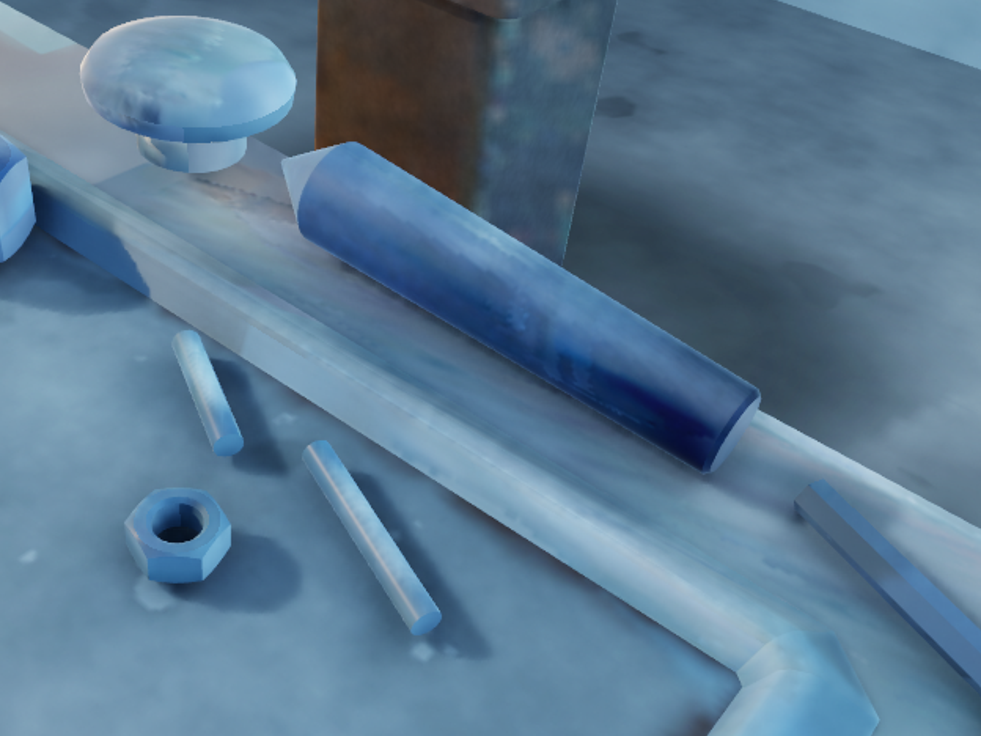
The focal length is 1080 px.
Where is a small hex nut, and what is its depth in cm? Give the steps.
Position in the image: (167, 507)
Edges: (126, 535), (230, 535)
Size in pixels = 230 - 126 = 104 px
Physical size ≈ 1.5 cm
Depth = focal length * physical size / size in pixels = 1080 * 1.5 / 104 = 15.6 cm
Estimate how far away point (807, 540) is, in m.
0.177
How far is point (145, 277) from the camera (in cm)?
20.0
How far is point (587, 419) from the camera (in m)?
0.191
